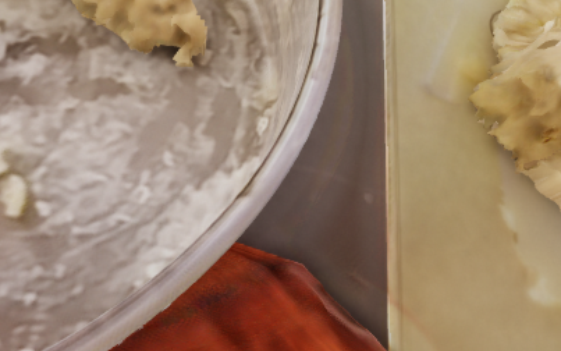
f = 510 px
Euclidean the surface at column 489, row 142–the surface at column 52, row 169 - 23 centimeters.
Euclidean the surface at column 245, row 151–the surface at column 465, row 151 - 13 centimeters.
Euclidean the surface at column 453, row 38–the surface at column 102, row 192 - 23 centimeters.
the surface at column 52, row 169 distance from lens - 24 centimeters.
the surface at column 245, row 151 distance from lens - 26 centimeters.
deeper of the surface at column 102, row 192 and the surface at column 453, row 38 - The surface at column 453, row 38.
